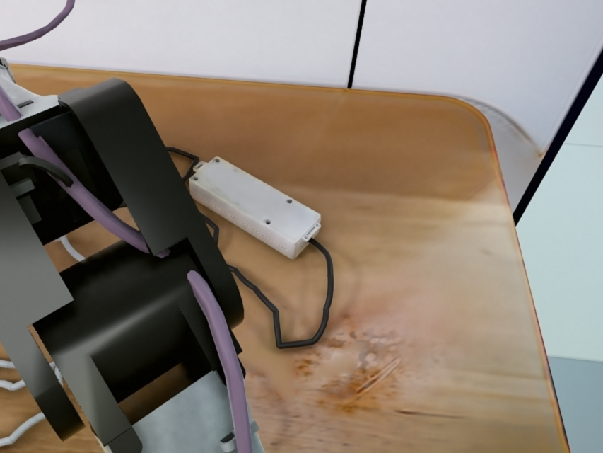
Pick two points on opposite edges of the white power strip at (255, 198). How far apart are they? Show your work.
Physical span ≈ 6.0 cm
Edges: (239, 227), (265, 183)
Span in pixels = √((265 − 239)² + (227 − 183)²) = 51 px
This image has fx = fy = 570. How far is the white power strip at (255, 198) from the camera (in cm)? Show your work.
Depth = focal length × physical span ÷ span in pixels = 570 × 6.0 ÷ 51 = 67.1 cm
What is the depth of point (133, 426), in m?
0.224
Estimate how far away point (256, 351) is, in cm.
55.9
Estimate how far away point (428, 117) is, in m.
0.793
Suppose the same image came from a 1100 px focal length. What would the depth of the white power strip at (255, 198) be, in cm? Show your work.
Depth = focal length × physical span ÷ span in pixels = 1100 × 6.0 ÷ 51 = 129.4 cm
